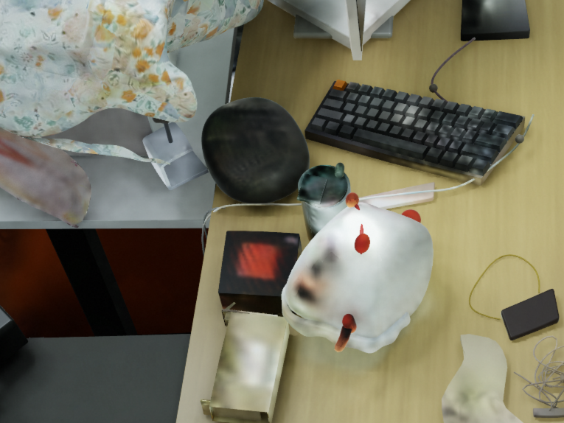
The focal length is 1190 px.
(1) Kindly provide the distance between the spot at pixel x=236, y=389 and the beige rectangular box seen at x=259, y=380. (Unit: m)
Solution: 0.04
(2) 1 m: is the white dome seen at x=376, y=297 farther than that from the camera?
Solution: Yes
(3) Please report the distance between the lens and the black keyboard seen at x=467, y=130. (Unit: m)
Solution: 1.96
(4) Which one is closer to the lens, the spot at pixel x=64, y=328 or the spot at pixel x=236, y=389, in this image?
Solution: spot at pixel x=236, y=389
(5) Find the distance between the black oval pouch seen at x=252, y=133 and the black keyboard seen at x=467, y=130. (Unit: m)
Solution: 0.36
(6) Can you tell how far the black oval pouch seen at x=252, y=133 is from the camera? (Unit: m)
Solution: 1.95
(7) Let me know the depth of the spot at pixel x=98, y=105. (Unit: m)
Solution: 1.81
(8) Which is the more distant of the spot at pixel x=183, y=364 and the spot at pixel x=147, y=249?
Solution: spot at pixel x=147, y=249
